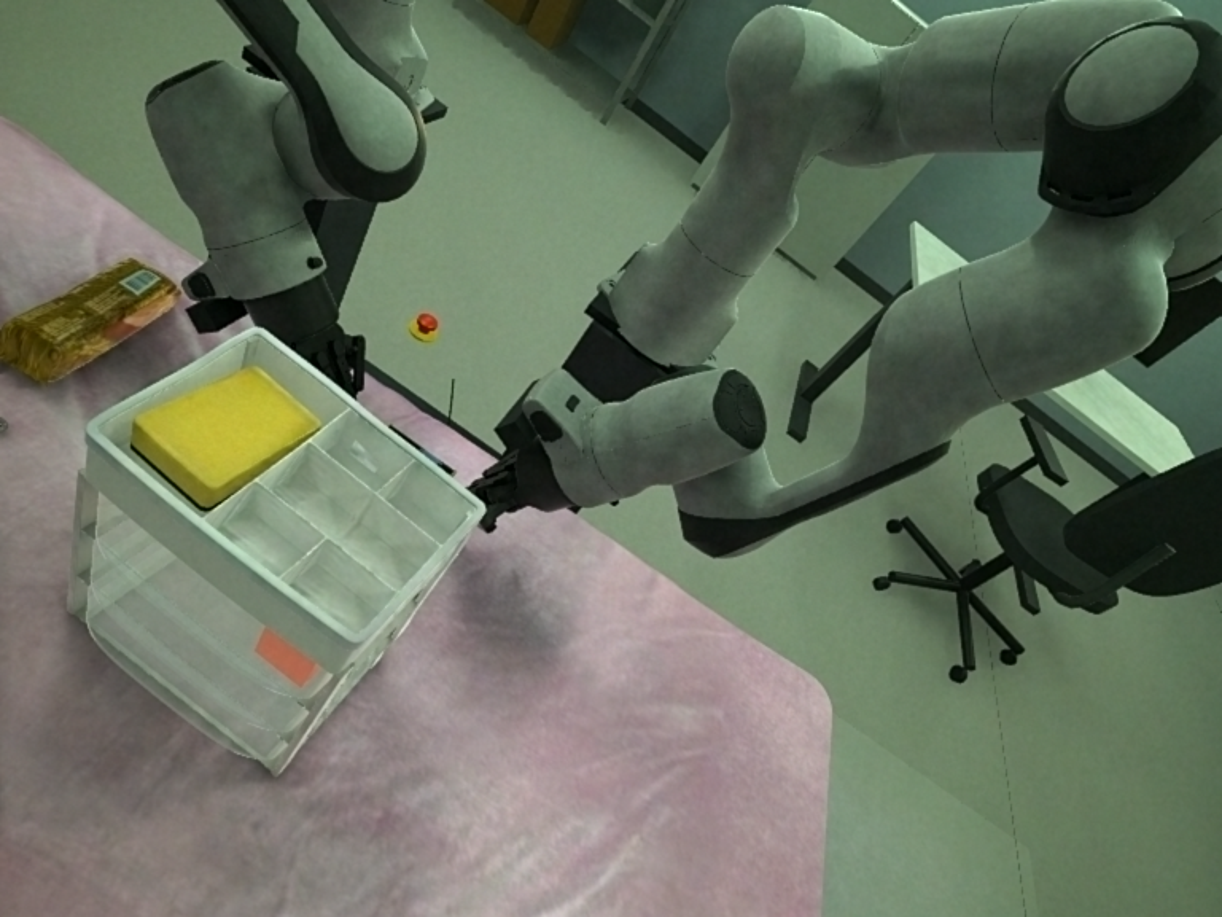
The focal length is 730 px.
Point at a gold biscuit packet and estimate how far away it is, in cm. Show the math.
Location: (93, 312)
Opposite edges: (9, 364), (163, 274)
Size in the image = √((163 - 9)² + (364 - 274)²) = 178 px
Real size ≈ 16.4 cm
Distance = focal length · real size / size in the image = 730 · 16.4 / 178 = 67.3 cm
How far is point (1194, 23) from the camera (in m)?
0.43
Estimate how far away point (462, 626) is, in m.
0.74
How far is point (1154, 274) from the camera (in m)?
0.47
